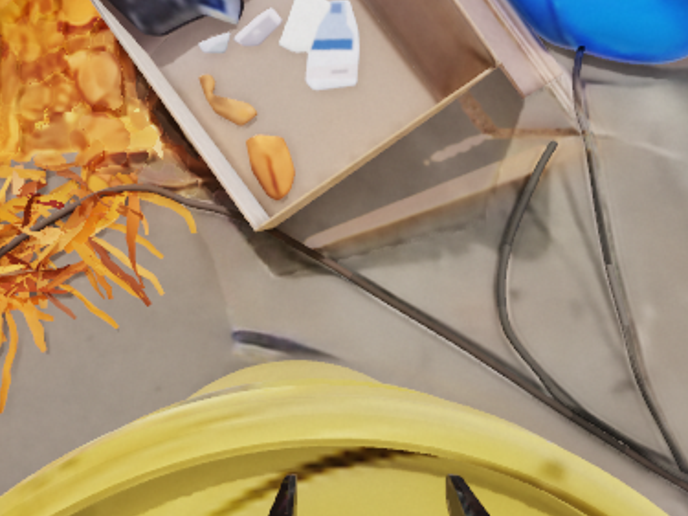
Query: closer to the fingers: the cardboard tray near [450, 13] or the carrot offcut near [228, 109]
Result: That would be the cardboard tray.
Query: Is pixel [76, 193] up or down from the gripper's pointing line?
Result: Go down.
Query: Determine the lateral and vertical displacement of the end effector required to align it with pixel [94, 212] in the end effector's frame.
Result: It's 8.2 inches left and 1.8 inches down in the gripper's frame.
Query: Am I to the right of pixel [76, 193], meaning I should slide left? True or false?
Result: true
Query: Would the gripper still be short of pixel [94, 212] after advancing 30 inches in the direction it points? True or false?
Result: false
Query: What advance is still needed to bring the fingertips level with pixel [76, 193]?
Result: Approximately 13.5 inches.
